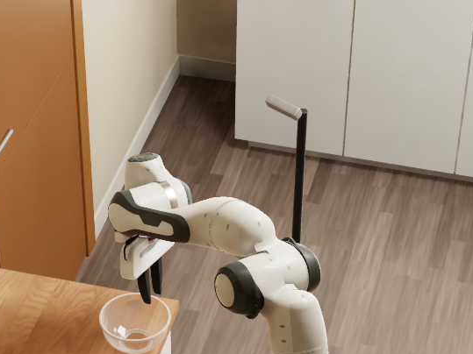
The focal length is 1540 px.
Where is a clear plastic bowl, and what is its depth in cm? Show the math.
Pixel: (140, 332)
Opposite edges: (105, 337), (167, 306)
Size in pixels = sqrt((167 - 105)^2 + (337 - 306)^2) = 69 px
Physical size ≈ 15.9 cm
Distance from the camera = focal length * physical size / size in pixels = 1540 * 15.9 / 69 = 354.9 cm
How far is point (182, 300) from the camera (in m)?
4.958
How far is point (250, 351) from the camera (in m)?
4.786
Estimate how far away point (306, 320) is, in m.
2.921
